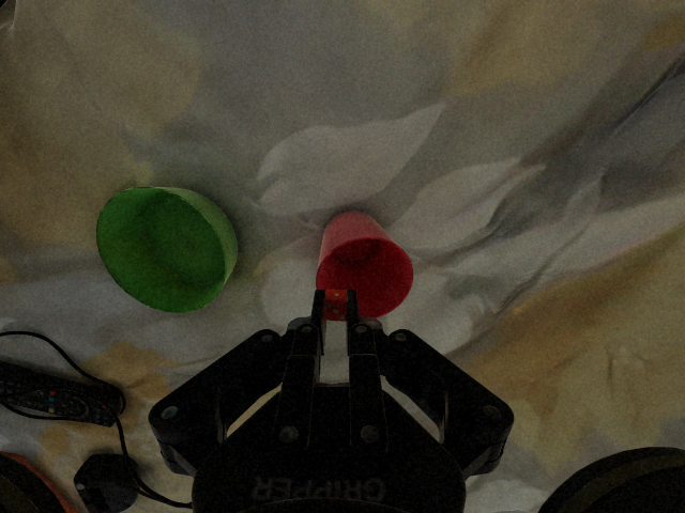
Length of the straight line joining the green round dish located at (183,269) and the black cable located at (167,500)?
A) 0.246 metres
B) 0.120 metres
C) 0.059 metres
A)

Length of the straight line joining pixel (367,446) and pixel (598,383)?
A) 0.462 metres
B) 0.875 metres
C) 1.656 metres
A)

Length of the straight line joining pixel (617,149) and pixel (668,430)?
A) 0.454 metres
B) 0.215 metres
A)

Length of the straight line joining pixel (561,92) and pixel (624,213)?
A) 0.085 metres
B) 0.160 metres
B)

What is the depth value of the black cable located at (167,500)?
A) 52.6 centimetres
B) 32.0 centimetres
B)

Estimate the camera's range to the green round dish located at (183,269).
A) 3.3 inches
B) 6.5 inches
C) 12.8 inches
C)

